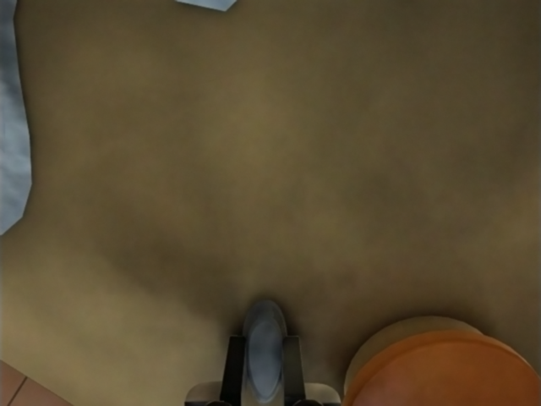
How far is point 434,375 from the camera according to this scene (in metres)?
0.147

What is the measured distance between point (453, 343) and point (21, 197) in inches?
6.65

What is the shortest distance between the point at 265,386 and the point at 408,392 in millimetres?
58

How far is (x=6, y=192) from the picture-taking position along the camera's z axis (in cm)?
15.7

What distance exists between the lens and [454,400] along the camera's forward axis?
0.491 ft

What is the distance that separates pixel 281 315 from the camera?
168mm

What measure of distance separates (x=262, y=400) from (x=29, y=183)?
0.129 meters

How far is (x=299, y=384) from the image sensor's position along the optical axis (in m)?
0.142

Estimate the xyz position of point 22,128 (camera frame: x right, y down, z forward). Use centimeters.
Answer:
(-9.2, -2.7, 15.3)

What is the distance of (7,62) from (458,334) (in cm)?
18.8

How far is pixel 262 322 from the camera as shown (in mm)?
165

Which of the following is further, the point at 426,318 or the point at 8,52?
the point at 426,318

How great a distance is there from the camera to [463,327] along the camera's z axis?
0.539 feet

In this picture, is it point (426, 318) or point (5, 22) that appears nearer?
point (5, 22)

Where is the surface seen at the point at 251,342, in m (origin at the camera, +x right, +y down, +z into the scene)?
(-0.008, 0.057, 0.168)

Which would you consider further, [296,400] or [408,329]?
[408,329]

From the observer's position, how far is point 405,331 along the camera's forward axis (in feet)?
0.534

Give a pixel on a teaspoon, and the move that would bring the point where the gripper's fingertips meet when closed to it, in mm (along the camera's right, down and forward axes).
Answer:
[258,329], offset (-3, -15, -8)
